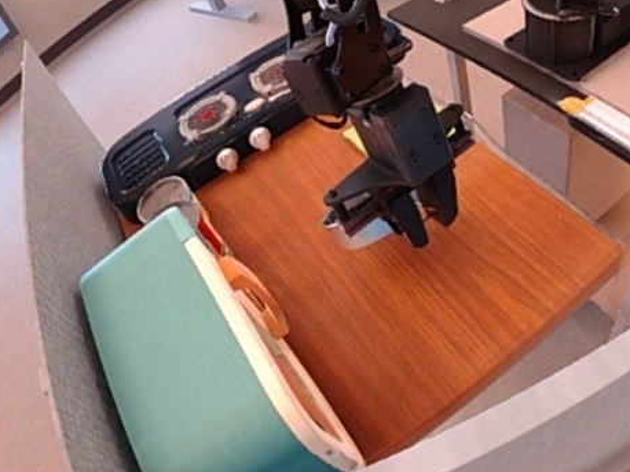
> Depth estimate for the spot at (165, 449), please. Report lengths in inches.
roughly 10.5 in
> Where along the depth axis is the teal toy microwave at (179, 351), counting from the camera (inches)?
roughly 12.0 in
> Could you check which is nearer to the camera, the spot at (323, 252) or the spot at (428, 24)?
the spot at (323, 252)
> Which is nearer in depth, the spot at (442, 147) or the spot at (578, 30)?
the spot at (442, 147)
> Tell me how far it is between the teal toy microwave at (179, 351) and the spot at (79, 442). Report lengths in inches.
roughly 3.4 in
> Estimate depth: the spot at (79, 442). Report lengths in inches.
roughly 9.6 in
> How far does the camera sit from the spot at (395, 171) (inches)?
roughly 10.5 in
